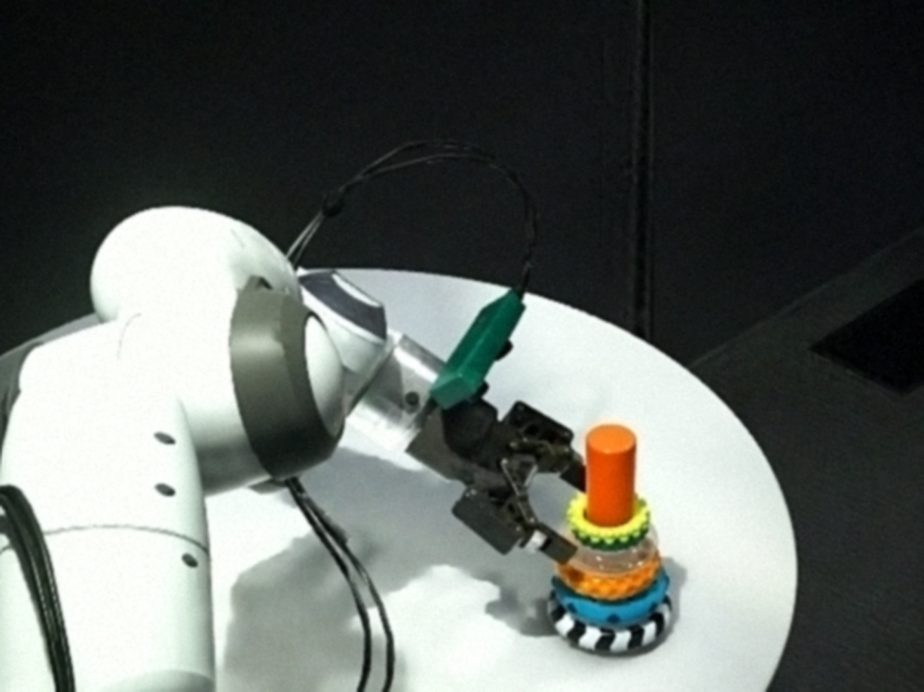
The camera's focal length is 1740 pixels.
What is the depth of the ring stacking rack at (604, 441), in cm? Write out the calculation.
Real span ≈ 8.6 cm
Edges: (611, 424), (611, 527)
Apparent span = 527 − 424 = 103 px
Distance = focal length × real span ÷ apparent span = 1740 × 8.6 ÷ 103 = 145.3 cm
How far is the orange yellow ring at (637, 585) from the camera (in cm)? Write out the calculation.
Real span ≈ 7.8 cm
Edges: (565, 583), (658, 572)
Apparent span = √((658 − 565)² + (583 − 572)²) = 94 px
Distance = focal length × real span ÷ apparent span = 1740 × 7.8 ÷ 94 = 144.4 cm
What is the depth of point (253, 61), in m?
2.56
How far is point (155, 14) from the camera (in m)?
2.41
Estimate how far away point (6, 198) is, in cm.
237.5
